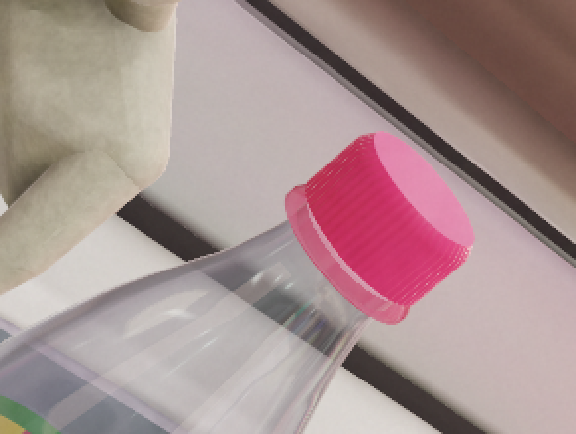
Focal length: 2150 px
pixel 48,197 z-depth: 55.5 cm
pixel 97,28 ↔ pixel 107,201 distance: 4.6 cm
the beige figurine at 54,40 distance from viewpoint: 56.2 cm
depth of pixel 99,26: 56.3 cm
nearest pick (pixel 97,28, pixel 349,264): Pixel 349,264
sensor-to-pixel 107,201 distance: 55.5 cm
